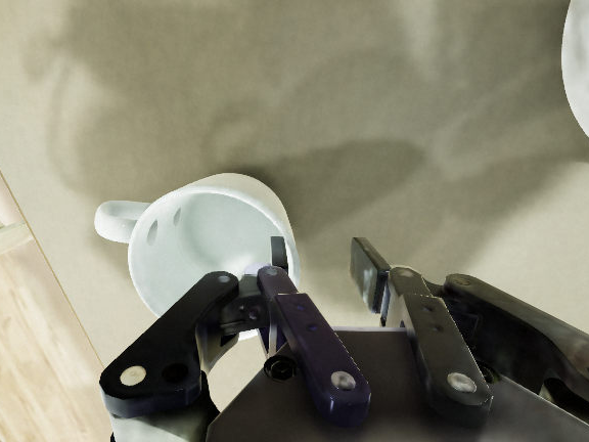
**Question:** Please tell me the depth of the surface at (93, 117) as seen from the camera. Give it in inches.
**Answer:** Approx. 7.9 in.

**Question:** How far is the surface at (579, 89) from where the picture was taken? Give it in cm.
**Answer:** Approx. 15.7 cm.

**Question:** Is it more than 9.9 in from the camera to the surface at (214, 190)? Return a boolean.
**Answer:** False

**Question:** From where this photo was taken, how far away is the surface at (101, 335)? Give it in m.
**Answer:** Approx. 0.264 m.

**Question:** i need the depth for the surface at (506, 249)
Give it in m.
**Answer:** Approx. 0.239 m.

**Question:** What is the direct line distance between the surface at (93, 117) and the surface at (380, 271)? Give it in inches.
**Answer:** Approx. 8.1 in.

